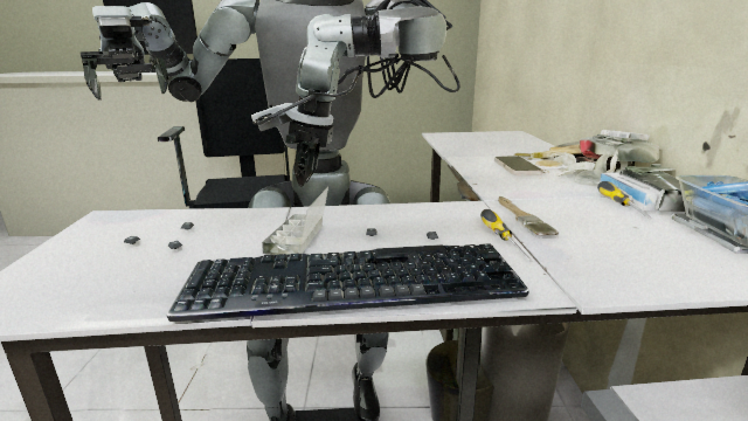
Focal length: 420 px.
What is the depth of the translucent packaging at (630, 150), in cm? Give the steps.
True size ≈ 18.9 cm
Endpoints: (579, 143), (659, 154)
Size in the image = √((659 - 579)² + (154 - 143)²) = 81 px
Distance = focal length × true size / size in the image = 420 × 18.9 / 81 = 98.0 cm
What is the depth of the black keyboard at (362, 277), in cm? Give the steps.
True size ≈ 43.0 cm
Endpoints: (180, 291), (511, 267)
Size in the image = √((511 - 180)² + (291 - 267)²) = 332 px
Distance = focal length × true size / size in the image = 420 × 43.0 / 332 = 54.4 cm
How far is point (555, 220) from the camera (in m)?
0.78
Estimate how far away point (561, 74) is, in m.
1.45
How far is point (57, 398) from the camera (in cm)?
57.6
